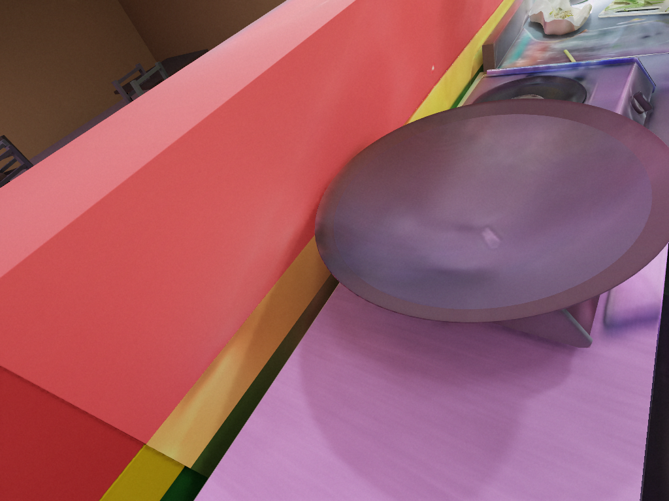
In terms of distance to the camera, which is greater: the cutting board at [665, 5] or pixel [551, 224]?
cutting board at [665, 5]
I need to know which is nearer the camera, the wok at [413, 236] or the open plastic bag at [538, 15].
wok
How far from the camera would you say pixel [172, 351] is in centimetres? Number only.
53.3
